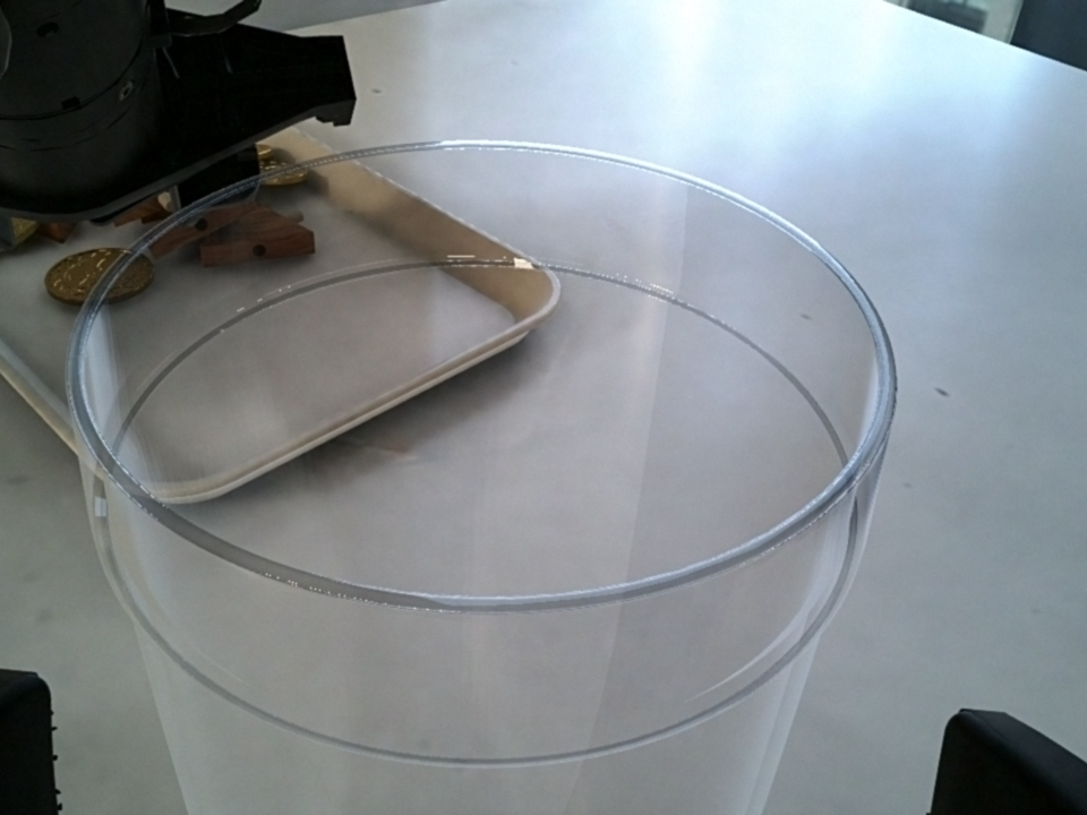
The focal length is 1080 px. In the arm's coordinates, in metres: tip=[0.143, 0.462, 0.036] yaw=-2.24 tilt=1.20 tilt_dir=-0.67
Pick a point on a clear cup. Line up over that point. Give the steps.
Clear cup: pixel (497, 482)
Where the gripper would land: below the picture
Error right in the picture ≈ -0.001 m
Error up in the picture ≈ 0.067 m
Picture right, in the arm's axes = (cos(yaw), sin(yaw)) = (cos(-2.24), sin(-2.24)) = (-0.620, -0.784)
Picture up, in the arm's axes = (-sin(yaw), cos(yaw)) = (0.784, -0.620)
Move = error right × picture right + error up × picture up = -0.001 × (-0.620, -0.784) + 0.067 × (0.784, -0.620) = (0.053, -0.041) m
Target = tip + move = (0.143, 0.462) + (0.053, -0.041) = (0.196, 0.421) m
Length of the move = √(0.053² + (-0.041)²) = 0.067 m
Lined up before the move (within 0.02 m)? 0.067 ≥ 0.02, so no
